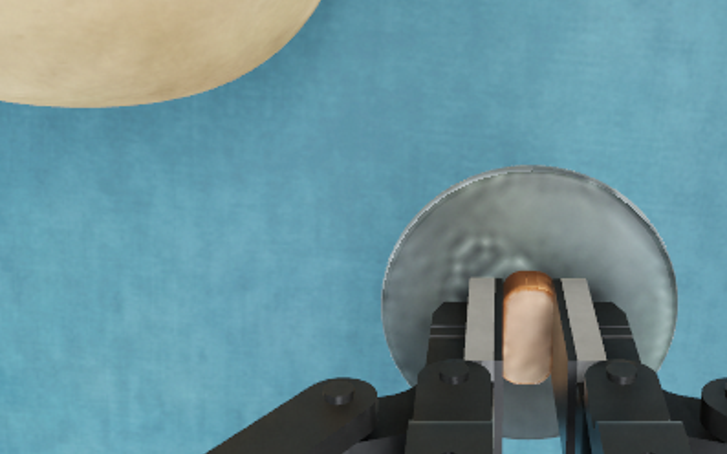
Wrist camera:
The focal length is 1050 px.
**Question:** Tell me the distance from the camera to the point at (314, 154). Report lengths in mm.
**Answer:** roughly 331 millimeters

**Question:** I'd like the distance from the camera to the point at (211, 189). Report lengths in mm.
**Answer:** roughly 339 millimeters

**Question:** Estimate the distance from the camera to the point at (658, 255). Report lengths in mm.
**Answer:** roughly 212 millimeters

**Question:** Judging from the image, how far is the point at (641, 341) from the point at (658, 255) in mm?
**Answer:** roughly 20 millimeters

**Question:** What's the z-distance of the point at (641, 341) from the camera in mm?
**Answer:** roughly 219 millimeters

